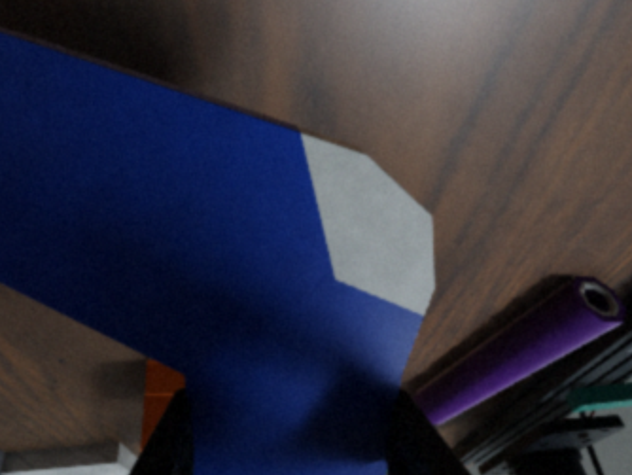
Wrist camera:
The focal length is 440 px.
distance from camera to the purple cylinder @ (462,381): 34.8 centimeters.
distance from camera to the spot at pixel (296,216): 8.7 centimeters.
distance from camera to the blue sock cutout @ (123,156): 7.8 centimeters.
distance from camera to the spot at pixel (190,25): 12.3 centimeters.
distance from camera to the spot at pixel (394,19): 13.4 centimeters.
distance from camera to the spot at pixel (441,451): 9.1 centimeters.
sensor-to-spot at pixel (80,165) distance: 7.8 centimeters.
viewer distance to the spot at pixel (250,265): 9.0 centimeters.
